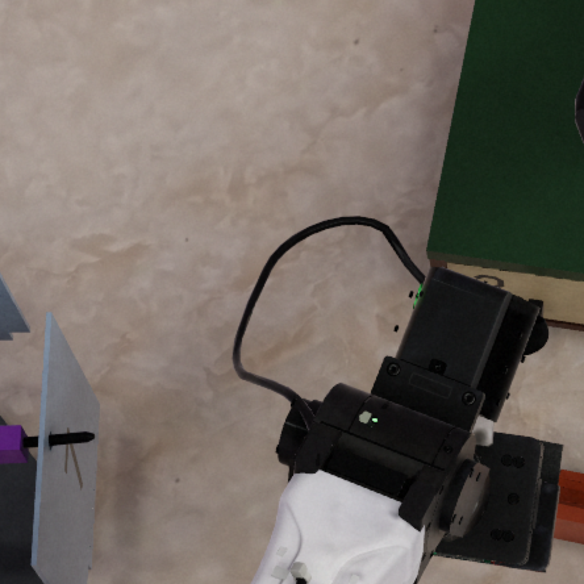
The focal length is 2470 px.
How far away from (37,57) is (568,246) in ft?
1.309

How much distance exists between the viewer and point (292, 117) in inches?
62.30

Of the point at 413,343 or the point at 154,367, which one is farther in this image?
the point at 154,367

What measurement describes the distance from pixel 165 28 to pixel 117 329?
8.42 inches

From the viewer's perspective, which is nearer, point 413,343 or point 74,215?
point 413,343

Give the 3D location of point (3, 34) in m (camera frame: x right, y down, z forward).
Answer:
(-0.191, -0.170, 1.628)

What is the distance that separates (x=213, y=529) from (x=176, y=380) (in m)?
0.099

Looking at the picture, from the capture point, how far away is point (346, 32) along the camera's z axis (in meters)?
1.603

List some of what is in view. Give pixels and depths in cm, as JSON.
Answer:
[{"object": "blue-grey panel", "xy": [79, 411], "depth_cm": 140.7}]

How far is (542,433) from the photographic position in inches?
58.41

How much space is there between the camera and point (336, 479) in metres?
1.078

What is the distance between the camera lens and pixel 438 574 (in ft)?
4.777

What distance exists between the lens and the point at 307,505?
1.068 metres

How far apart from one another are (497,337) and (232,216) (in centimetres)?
41.7

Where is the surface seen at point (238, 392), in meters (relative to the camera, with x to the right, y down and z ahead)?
(-0.033, 0.061, 1.512)

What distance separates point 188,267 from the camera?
5.079 ft

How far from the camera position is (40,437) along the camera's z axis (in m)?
1.311
